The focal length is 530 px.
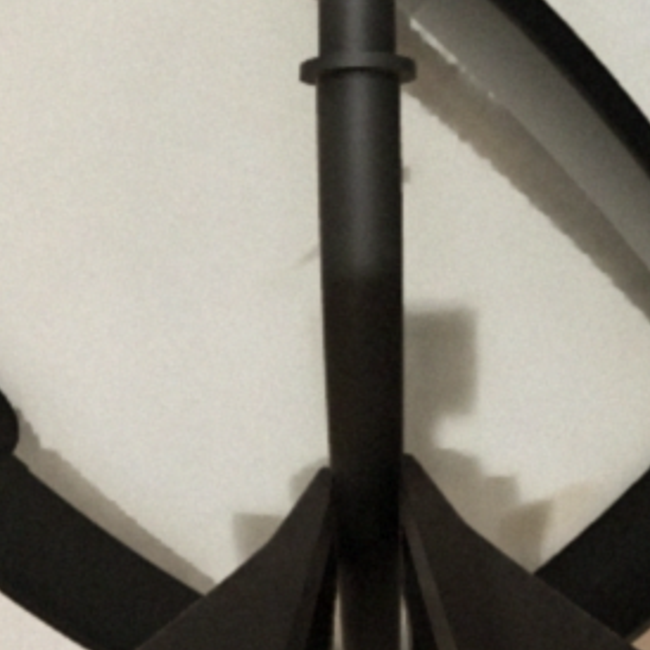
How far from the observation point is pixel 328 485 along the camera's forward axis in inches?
3.90

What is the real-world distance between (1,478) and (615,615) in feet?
0.673

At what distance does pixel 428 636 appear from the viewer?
8.5cm

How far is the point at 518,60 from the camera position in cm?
9.1

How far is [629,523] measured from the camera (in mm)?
159

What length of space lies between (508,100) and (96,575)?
181mm

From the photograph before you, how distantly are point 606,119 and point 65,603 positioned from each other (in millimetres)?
181

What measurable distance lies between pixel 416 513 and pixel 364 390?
25mm

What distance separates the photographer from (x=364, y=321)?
0.303 feet

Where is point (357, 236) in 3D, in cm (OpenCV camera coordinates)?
(0.5, -1.5, 8.9)

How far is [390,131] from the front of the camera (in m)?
0.085

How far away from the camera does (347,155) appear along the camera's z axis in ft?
0.280

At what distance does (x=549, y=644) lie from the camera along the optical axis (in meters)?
0.044

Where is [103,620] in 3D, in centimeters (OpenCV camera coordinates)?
(-6.7, 8.9, 13.4)

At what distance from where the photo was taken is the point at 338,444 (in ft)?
0.333

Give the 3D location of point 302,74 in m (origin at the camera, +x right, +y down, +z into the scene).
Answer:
(-0.004, -0.043, 0.085)
